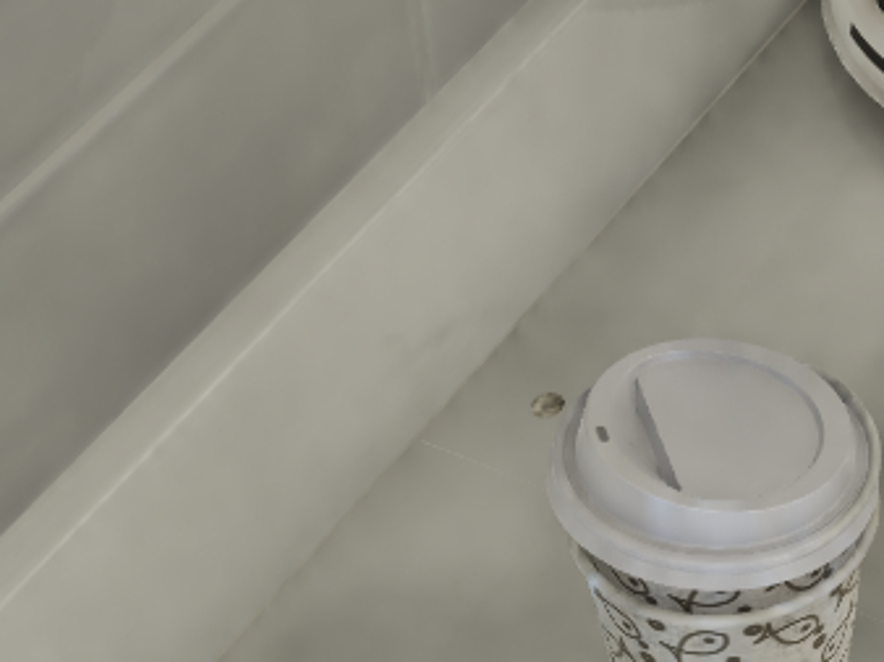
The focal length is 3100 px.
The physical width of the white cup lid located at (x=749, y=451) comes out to 88 mm.
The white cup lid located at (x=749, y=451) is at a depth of 844 mm.
